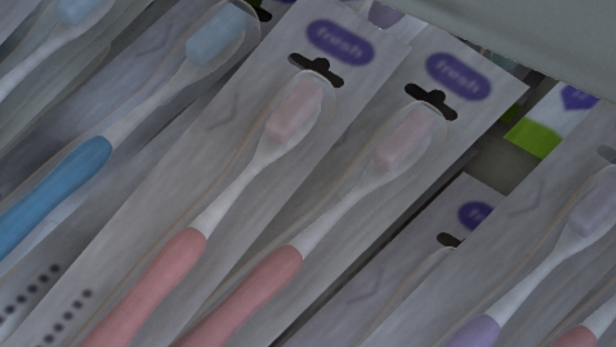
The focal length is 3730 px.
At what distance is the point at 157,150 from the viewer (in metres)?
1.315

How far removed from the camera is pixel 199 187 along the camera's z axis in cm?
128.9

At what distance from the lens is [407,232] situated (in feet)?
4.315

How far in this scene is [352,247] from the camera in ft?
4.240

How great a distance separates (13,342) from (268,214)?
0.329ft

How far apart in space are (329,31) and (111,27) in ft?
0.270

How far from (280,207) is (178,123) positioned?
5.9 cm

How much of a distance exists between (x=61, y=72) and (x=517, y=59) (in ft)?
1.570

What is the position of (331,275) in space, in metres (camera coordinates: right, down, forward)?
(0.008, 0.035, 1.285)

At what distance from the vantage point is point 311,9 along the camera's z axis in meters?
1.333

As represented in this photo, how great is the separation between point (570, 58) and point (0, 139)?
1.583 ft

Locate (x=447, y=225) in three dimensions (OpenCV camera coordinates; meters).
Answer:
(0.049, 0.018, 1.316)

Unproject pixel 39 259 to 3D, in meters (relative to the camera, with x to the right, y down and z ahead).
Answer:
(-0.093, 0.030, 1.288)

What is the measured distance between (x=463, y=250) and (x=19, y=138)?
6.85 inches

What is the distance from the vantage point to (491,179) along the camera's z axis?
1332 millimetres

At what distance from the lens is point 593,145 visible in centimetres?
130.8

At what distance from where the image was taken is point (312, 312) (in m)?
1.297

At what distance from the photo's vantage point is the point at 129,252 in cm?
127.3
